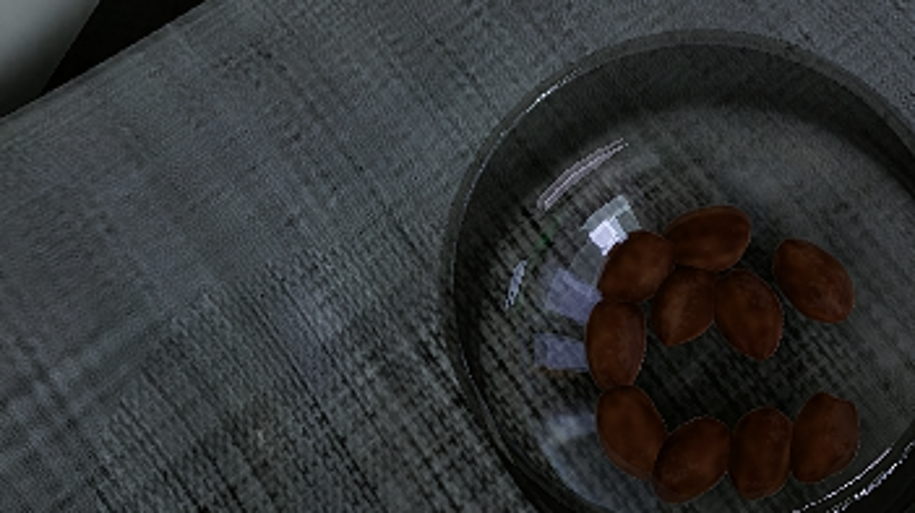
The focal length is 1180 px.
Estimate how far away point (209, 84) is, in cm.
29.8
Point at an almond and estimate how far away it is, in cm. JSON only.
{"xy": [616, 412], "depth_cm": 25.0}
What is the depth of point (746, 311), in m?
0.25
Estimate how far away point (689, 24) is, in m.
0.28
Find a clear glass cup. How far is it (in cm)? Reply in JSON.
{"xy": [772, 167], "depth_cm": 24.5}
